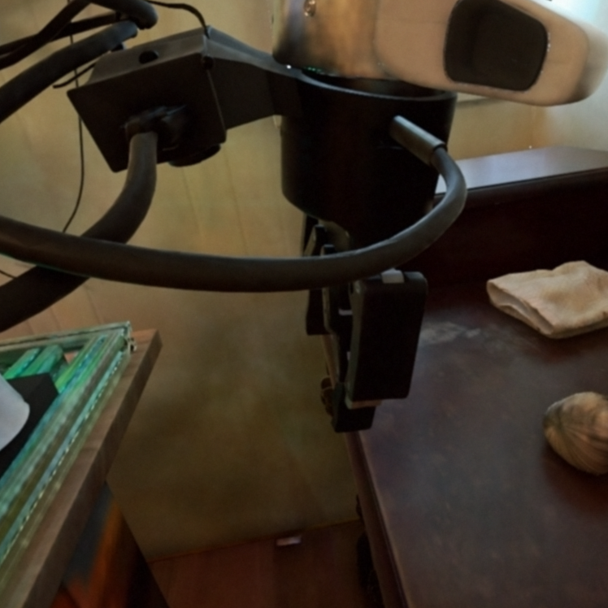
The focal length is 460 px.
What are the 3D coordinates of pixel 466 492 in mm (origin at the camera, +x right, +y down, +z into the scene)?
(108, 125, 287)

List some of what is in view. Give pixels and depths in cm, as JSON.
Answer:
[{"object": "white towel", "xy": [527, 294], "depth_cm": 46.4}]

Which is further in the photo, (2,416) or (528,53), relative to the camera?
(2,416)

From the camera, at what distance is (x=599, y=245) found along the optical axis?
1.971 ft

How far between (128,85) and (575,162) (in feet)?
2.149

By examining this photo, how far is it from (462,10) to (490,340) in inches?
14.54

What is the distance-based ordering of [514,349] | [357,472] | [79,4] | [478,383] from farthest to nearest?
[514,349], [478,383], [357,472], [79,4]

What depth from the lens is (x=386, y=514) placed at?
0.283 m

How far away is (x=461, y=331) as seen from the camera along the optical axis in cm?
48.7

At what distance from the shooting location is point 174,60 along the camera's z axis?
0.128 meters

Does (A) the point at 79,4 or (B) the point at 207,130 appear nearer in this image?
(B) the point at 207,130

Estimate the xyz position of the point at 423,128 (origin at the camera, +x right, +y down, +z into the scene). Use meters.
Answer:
(0.048, -0.068, 0.183)

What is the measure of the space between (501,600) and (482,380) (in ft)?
0.674

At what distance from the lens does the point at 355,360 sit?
0.631 ft

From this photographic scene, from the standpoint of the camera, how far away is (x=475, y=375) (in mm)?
408

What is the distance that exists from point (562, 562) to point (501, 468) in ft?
0.245

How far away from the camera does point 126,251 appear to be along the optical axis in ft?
0.208

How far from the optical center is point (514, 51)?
141 millimetres
